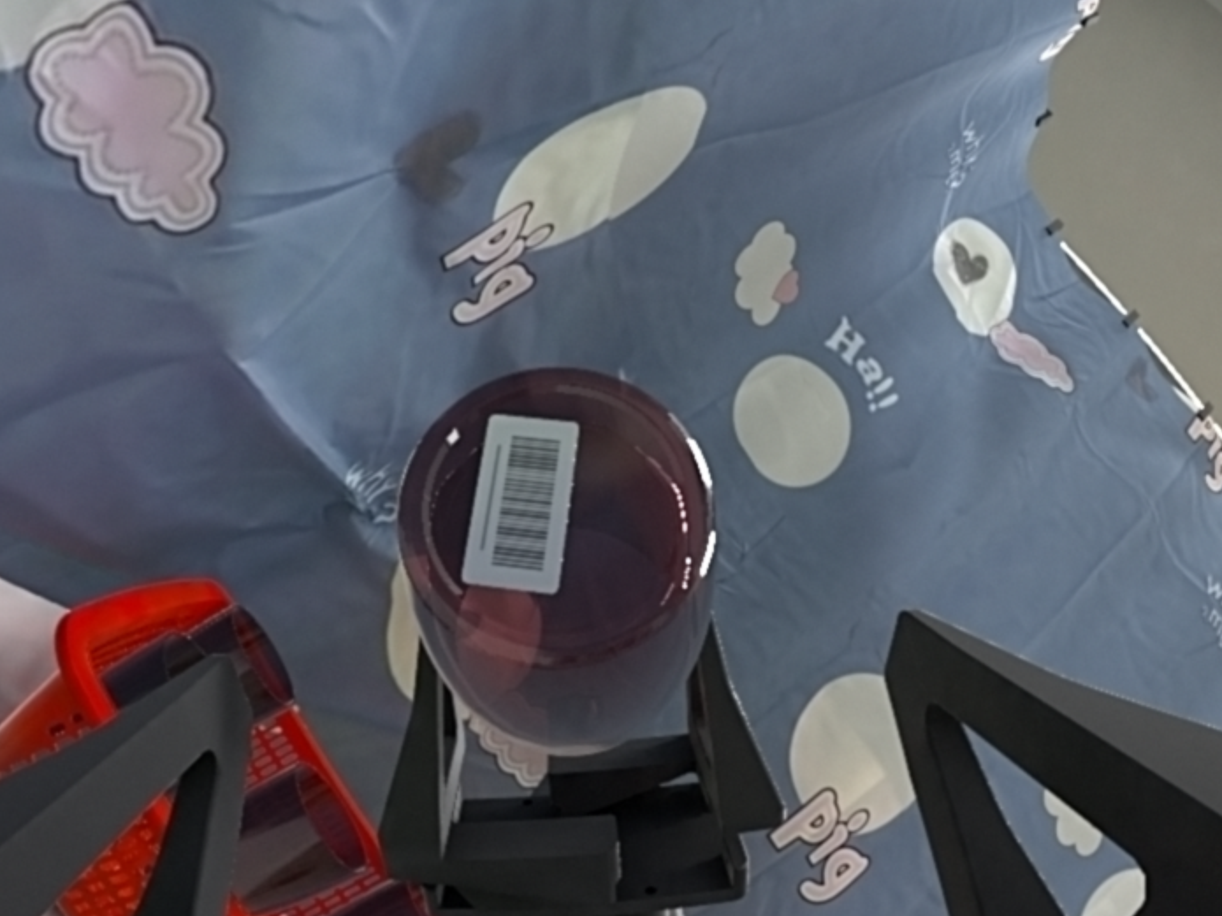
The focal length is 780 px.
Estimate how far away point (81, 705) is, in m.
0.262
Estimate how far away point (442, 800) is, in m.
0.210
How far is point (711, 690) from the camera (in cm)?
21.2
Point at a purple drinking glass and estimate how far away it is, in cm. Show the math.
Pixel: (549, 489)
Opposite edges: (401, 561), (717, 561)
Span in pixels = 717 - 401 = 316 px
Physical span ~ 5.1 cm
Depth = focal length * physical span / span in pixels = 780 * 5.1 / 316 = 12.6 cm
